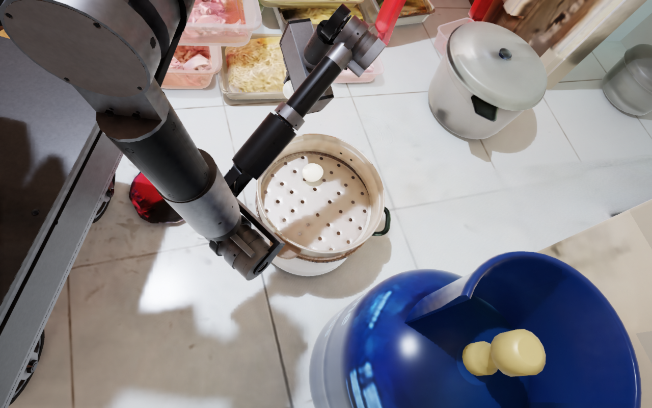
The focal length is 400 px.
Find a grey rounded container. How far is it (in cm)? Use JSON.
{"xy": [626, 94], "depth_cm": 151.5}
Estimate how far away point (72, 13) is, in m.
0.21
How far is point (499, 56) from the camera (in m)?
1.15
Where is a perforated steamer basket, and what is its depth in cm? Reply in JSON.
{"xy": [327, 189], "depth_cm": 92.7}
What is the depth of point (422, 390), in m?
0.49
